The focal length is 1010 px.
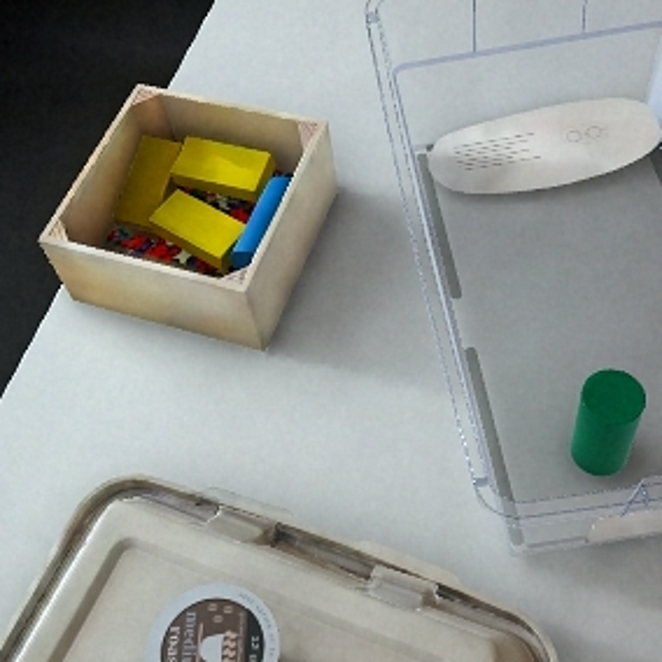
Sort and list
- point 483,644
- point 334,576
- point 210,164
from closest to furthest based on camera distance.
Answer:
point 483,644 < point 334,576 < point 210,164

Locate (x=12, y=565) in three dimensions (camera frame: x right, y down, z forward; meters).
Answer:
(-0.169, 0.124, 0.541)

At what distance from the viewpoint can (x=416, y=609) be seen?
450 millimetres

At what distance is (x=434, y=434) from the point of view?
0.556 m

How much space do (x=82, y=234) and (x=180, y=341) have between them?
91 millimetres

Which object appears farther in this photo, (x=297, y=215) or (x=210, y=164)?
(x=210, y=164)

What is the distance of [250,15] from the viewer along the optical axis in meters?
0.759

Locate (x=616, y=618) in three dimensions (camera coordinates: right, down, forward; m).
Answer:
(0.137, 0.138, 0.494)

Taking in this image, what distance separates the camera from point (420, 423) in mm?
561

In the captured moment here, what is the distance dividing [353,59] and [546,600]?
403 mm

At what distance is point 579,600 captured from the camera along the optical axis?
501mm

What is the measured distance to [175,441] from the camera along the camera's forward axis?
570mm

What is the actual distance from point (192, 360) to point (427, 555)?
0.181 meters

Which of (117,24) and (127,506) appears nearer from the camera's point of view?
(127,506)

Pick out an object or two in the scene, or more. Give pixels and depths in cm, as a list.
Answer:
- green cylinder [611,434]: 48.9 cm
- wooden box [134,285]: 58.3 cm
- yellow block [141,201]: 64.2 cm
- clear container [509,301]: 59.1 cm
- white oval label [562,131]: 64.6 cm

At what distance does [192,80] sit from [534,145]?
0.833 ft

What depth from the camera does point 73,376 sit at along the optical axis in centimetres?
60.1

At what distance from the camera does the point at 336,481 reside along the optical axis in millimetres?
547
